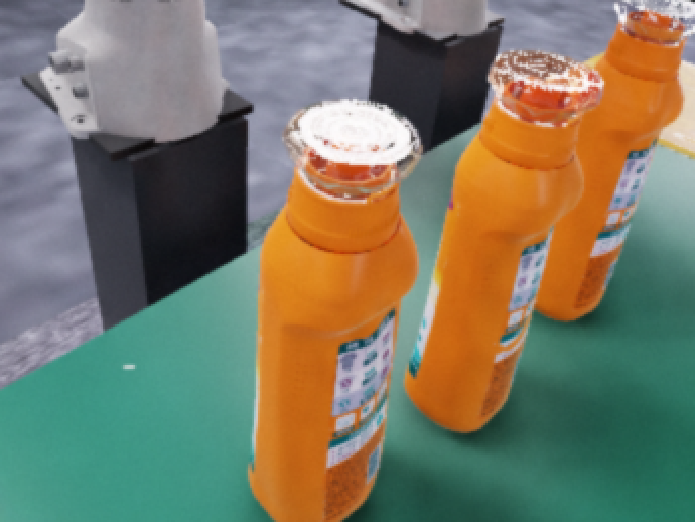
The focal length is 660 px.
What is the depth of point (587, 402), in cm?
53.5
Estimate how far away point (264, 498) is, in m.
0.418
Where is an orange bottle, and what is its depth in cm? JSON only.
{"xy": [536, 180], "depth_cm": 37.2}
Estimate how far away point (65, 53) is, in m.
0.681
